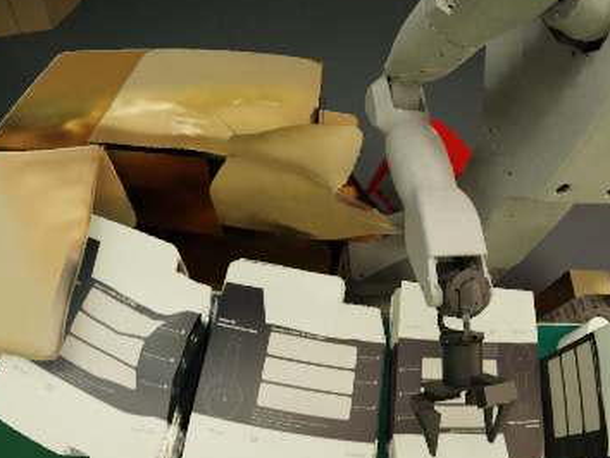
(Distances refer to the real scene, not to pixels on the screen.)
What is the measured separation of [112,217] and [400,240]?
878mm

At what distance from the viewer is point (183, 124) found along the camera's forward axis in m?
0.75

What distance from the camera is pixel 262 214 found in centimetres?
87.3

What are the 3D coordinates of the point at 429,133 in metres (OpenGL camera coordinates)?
(0.208, 0.159, -0.620)

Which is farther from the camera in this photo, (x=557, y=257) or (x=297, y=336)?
(x=557, y=257)

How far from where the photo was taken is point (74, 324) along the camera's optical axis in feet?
1.92

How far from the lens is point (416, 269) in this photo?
541mm

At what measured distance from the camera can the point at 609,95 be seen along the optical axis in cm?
35.2

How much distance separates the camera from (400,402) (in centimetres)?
66.8

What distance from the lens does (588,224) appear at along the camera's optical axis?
190.9 cm

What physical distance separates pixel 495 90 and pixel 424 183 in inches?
10.01

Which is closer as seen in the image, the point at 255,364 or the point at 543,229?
the point at 255,364

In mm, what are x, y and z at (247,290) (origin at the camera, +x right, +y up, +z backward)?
(-110, -116, -738)

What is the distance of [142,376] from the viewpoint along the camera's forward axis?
1.892ft

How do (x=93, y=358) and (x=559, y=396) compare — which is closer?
(x=93, y=358)

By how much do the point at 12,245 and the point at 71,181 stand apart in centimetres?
16.2

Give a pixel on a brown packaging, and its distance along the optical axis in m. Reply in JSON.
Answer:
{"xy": [217, 111], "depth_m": 0.777}

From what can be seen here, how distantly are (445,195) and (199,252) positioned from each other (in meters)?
0.76
